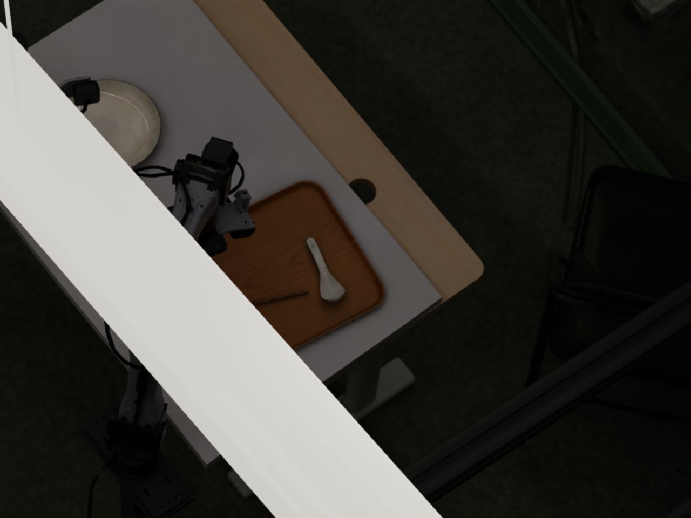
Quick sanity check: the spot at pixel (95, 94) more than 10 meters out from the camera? no
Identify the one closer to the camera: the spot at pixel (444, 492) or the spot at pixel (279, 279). the spot at pixel (444, 492)
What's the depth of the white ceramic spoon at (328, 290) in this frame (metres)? 4.49 meters
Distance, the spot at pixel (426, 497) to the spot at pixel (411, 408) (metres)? 2.29 meters
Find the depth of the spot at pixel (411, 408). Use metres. 5.09 meters
